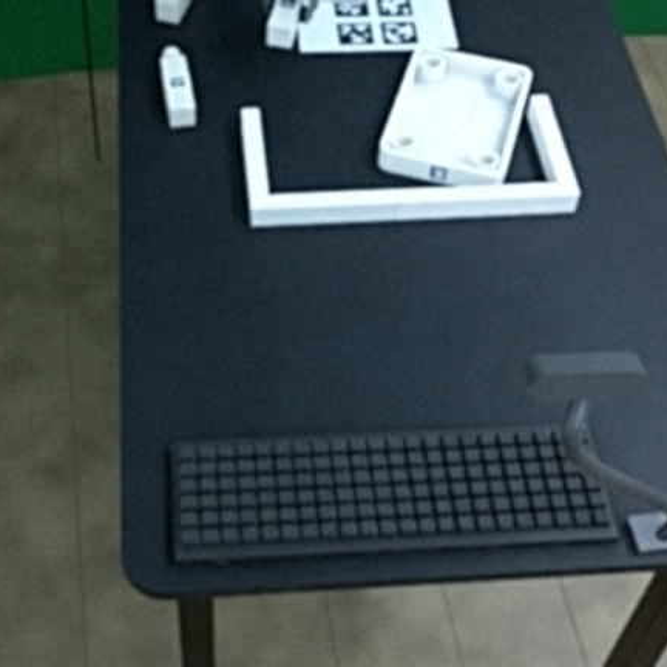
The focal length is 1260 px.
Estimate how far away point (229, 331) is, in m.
1.381
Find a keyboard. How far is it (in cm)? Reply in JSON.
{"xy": [371, 516], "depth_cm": 121.3}
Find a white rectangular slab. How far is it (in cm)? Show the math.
Pixel: (453, 124)
Edge pixels: (395, 105), (515, 132)
Span in the image = √((515 − 395)² + (132 − 105)²) = 123 px
Actual span ≈ 15.2 cm
Depth = focal length × actual span / span in the image = 1260 × 15.2 / 123 = 155.7 cm
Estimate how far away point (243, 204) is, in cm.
150.2
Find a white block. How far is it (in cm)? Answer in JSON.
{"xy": [287, 11], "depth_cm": 159.2}
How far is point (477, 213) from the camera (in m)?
1.492
